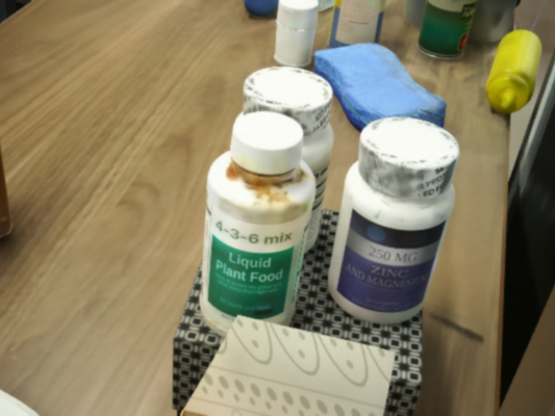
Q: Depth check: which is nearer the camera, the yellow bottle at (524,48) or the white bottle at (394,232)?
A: That would be the white bottle.
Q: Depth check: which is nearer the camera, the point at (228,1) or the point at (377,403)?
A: That would be the point at (377,403).
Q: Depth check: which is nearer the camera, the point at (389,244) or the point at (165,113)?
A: That would be the point at (389,244).
